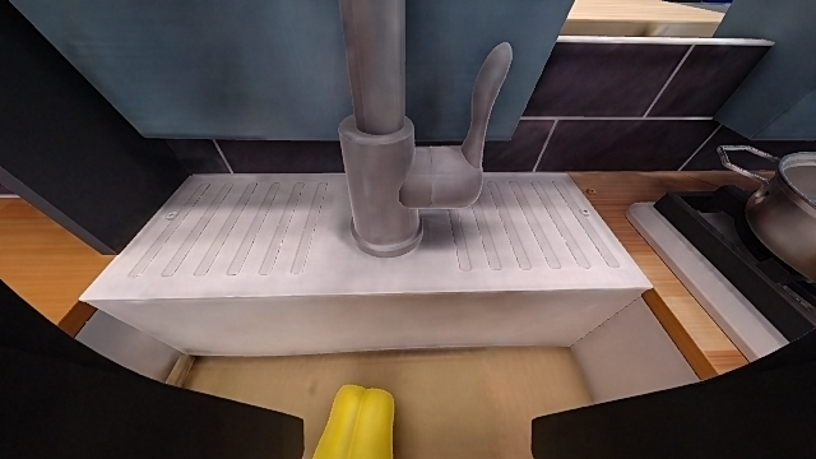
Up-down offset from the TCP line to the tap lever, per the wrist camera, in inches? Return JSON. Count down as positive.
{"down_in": -3.9}

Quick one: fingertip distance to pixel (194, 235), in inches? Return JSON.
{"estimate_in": 7.1}

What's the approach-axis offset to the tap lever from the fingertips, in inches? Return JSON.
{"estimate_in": 2.0}

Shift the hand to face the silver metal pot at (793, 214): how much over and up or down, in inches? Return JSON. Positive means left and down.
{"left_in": -6.8, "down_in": -2.8}

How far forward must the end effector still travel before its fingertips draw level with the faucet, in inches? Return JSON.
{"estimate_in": 0.9}

